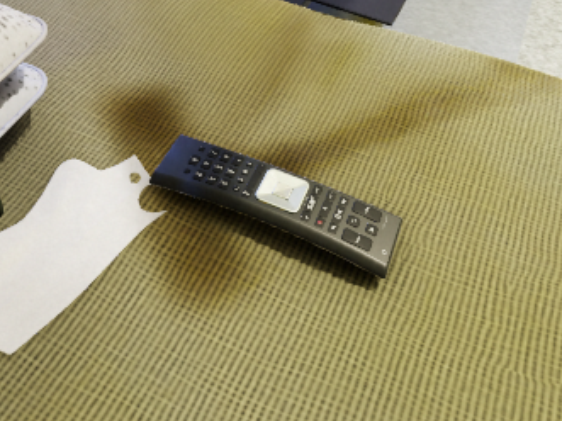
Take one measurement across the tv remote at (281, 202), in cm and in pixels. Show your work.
Physical span ≈ 19.1 cm
Edges: (166, 155), (393, 248)
Span in the image = sqrt((393 - 166)^2 + (248 - 155)^2) = 245 px
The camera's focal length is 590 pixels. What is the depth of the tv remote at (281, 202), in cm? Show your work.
Distance = focal length * physical span / span in the image = 590 * 19.1 / 245 = 46.0 cm
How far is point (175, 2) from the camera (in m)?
0.638
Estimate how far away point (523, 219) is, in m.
0.480
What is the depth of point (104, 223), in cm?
45.8
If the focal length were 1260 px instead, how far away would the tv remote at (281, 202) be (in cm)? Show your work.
Distance = focal length * physical span / span in the image = 1260 * 19.1 / 245 = 98.2 cm
